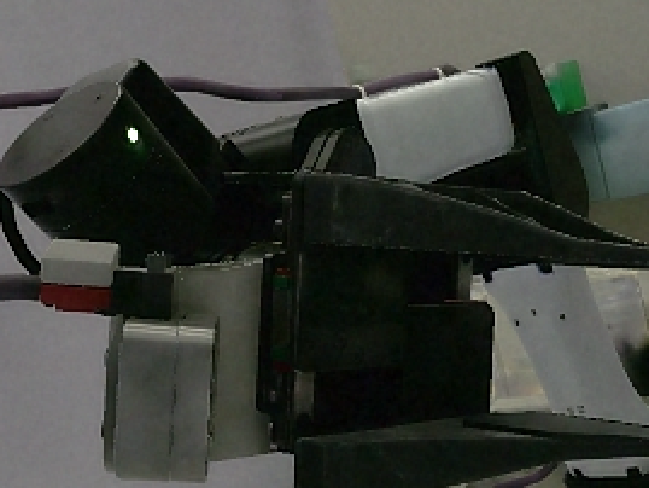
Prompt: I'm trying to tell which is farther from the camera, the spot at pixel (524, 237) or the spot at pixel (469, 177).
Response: The spot at pixel (469, 177)

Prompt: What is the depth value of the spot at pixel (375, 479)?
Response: 29.0 centimeters

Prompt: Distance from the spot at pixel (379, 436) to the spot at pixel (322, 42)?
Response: 83.3 centimeters

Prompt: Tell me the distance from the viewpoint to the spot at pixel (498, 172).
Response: 62.4 centimeters

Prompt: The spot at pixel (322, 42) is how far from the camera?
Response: 107.9 centimeters

